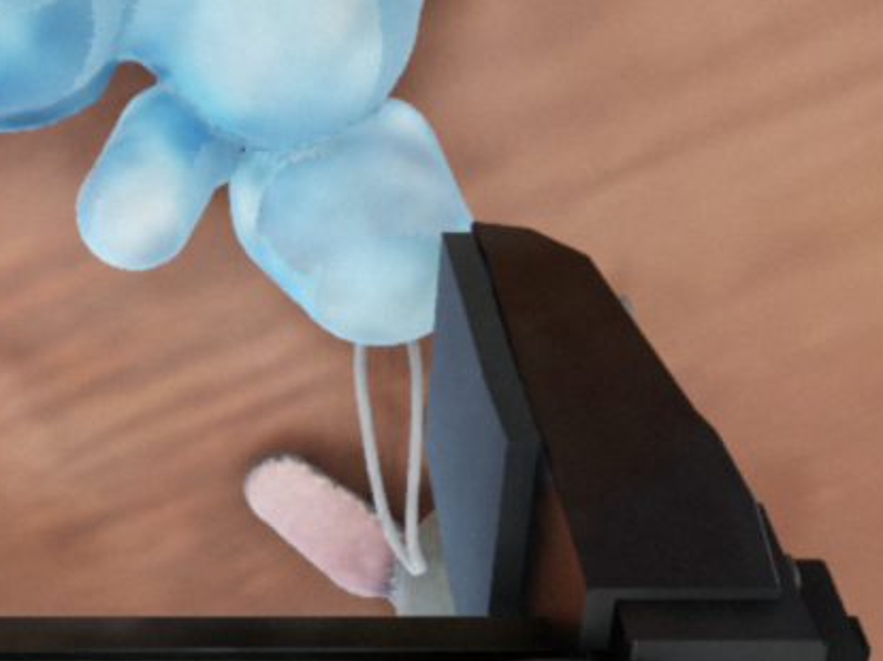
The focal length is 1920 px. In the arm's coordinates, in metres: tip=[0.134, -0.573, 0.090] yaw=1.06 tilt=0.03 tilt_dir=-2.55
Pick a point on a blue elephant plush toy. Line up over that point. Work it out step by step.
Blue elephant plush toy: pixel (348, 203)
Where the gripper would land: (145, 63)
Offset right in the image ≈ 0.022 m
Offset up in the image ≈ -0.010 m
Image right, in the arm's axes = (cos(yaw), sin(yaw)) = (cos(1.06), sin(1.06)) = (0.489, 0.872)
Image up, in the arm's axes = (-sin(yaw), cos(yaw)) = (-0.872, 0.489)
Move = offset right × image right + offset up × image up = 0.022 × (0.489, 0.872) + (-0.010) × (-0.872, 0.489) = (0.019, 0.014) m
Goal = tip + move = (0.134, -0.573) + (0.019, 0.014) = (0.153, -0.559) m
Distance to move = √(0.019² + 0.014²) = 0.024 m
Already lined up (within 0.02 m)? 0.024 ≥ 0.02, so no
